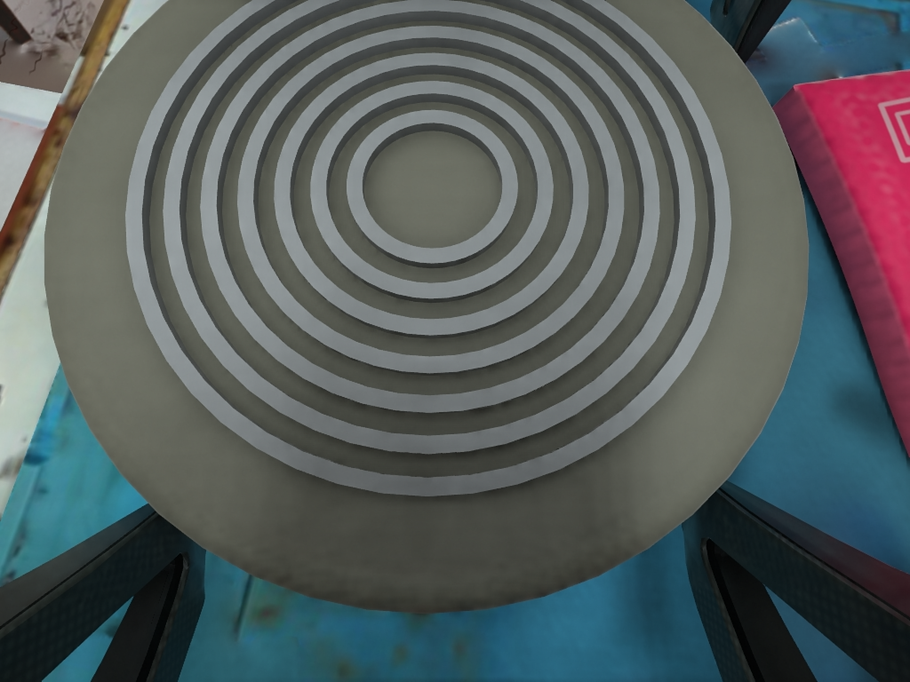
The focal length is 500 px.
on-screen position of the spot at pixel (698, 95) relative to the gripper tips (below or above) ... above
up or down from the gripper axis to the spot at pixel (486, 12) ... up
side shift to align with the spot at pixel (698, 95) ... 1.7 inches right
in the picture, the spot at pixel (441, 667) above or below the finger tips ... below
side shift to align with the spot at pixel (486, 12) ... 0.3 inches right
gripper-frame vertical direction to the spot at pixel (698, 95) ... up
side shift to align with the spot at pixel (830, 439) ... 3.8 inches right
